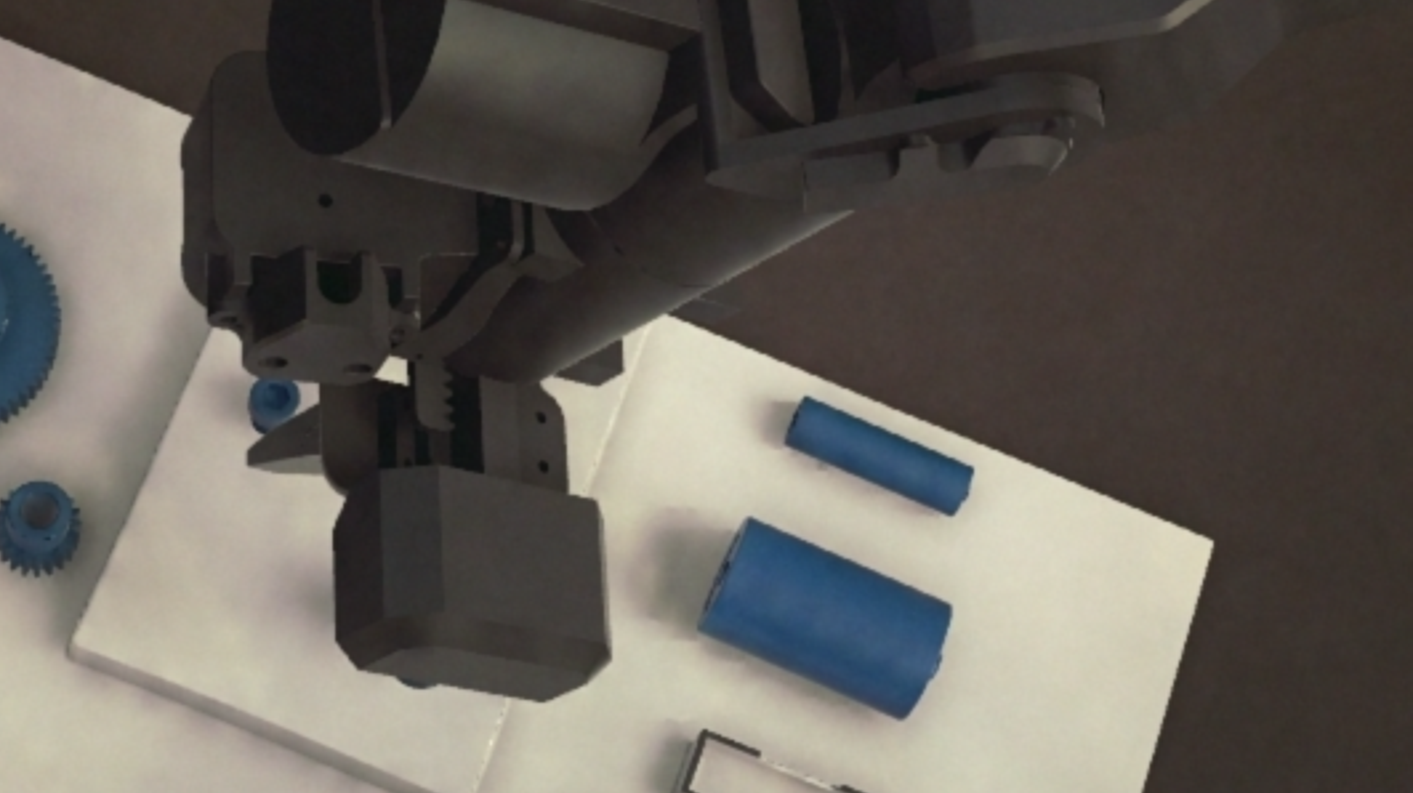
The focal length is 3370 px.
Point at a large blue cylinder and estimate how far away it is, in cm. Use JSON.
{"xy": [876, 621], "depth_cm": 85.3}
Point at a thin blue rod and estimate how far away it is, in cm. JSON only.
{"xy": [906, 469], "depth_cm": 89.2}
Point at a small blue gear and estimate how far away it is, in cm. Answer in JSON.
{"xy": [27, 544], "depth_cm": 83.7}
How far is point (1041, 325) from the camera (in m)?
0.941
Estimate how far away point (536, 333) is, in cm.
72.8
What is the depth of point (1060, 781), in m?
0.881
